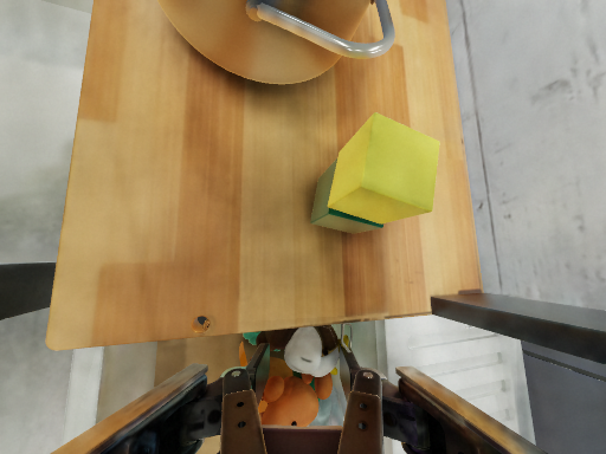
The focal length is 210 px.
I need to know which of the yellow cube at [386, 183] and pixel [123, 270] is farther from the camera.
pixel [123, 270]

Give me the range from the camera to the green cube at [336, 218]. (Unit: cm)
9.8

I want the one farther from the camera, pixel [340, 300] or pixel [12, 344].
pixel [12, 344]

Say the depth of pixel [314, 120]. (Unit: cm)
13.2

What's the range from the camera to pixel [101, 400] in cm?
9.8

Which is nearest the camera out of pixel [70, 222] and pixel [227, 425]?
pixel [227, 425]

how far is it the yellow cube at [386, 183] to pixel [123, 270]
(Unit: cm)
11.9

